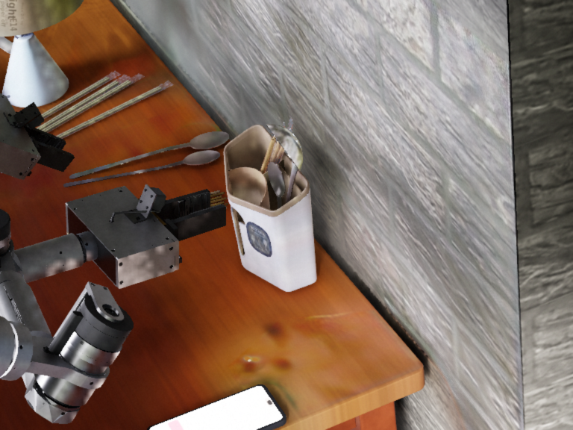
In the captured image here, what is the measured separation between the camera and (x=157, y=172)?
8.877 ft

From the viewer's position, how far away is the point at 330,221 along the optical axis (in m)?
2.519

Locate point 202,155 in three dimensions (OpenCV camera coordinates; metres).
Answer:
(-0.122, -0.086, 2.718)

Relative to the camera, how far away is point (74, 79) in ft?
9.613

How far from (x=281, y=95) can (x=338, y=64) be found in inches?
10.05

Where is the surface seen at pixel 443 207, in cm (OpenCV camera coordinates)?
(17.8, -0.8, 212.4)

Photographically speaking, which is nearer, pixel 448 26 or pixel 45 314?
pixel 448 26

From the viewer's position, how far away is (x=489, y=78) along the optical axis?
188.9cm

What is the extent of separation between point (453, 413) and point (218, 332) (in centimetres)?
32.0

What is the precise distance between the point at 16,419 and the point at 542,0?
0.899m

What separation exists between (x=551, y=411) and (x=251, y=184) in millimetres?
553

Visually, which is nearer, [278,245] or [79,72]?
[278,245]

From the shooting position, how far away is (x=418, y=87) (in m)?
2.068

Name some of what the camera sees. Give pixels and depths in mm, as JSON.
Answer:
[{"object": "silver perforated steel ladle", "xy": [279, 131], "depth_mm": 2343}, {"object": "long steel spoon", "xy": [214, 137], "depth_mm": 2752}, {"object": "wrapped chopsticks", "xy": [76, 128], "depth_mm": 2811}]

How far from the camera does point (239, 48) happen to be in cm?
262.8

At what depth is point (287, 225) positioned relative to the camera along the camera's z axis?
94.00 inches

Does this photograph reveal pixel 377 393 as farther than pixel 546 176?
Yes

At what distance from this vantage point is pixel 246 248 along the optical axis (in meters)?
2.471
